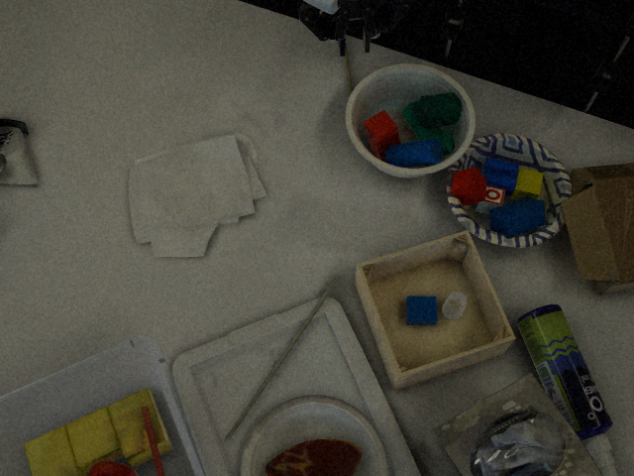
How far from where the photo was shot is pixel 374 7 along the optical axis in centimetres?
88.9

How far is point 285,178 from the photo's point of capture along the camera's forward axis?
93.2cm

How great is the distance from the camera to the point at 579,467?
66.6 cm

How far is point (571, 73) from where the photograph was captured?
6.227 feet

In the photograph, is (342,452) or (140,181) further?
(140,181)

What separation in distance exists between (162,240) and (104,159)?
140mm

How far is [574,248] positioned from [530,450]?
268 millimetres

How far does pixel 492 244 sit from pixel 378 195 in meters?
0.148

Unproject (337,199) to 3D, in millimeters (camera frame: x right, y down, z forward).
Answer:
(25, -47, 920)

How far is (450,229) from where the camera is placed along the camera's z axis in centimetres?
90.3

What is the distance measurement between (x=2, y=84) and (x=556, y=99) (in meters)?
1.341

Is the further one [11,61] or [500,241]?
[11,61]

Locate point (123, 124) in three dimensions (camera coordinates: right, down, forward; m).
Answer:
(-0.248, -0.145, 0.964)

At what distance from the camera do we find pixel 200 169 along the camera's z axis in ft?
3.052

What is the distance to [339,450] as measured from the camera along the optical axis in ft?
2.551

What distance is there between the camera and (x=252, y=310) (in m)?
0.863

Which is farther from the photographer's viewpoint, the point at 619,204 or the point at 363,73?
the point at 363,73

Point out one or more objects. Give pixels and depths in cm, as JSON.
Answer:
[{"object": "yellow segmented block", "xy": [103, 439], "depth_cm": 77.3}, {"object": "blue block", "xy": [515, 219], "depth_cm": 85.3}, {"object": "napkin", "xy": [206, 196], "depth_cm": 91.7}, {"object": "small wooden box", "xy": [439, 268], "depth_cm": 87.9}]
